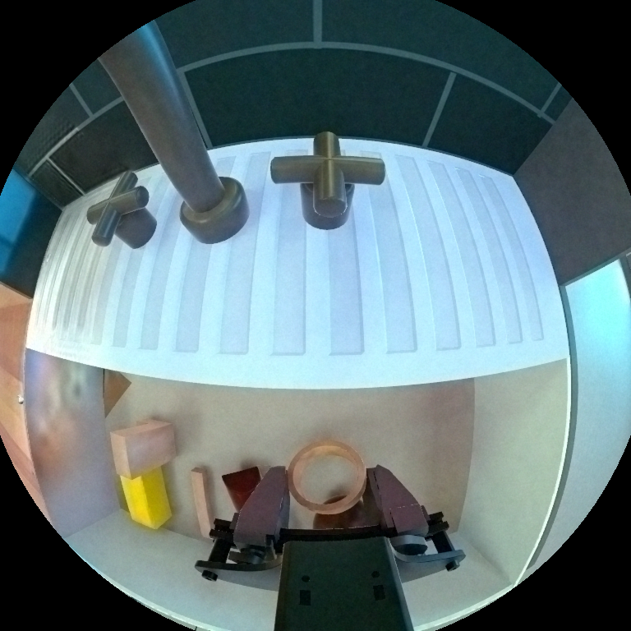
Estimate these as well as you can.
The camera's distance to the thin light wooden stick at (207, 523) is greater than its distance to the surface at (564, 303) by 4 cm.
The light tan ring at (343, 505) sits 8 cm from the camera.
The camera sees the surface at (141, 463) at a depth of 10 cm.
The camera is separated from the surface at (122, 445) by 9 cm.
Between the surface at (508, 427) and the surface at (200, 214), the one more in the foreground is the surface at (200, 214).
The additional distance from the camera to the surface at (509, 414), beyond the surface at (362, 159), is 5 cm.
